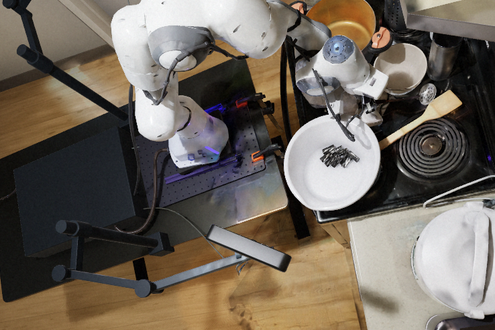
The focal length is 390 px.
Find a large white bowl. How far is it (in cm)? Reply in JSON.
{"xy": [309, 175], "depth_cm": 125.8}
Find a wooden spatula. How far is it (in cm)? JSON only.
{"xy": [438, 108], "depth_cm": 118.2}
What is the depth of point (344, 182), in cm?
122.5
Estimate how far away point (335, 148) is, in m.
1.24
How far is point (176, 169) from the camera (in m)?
1.43
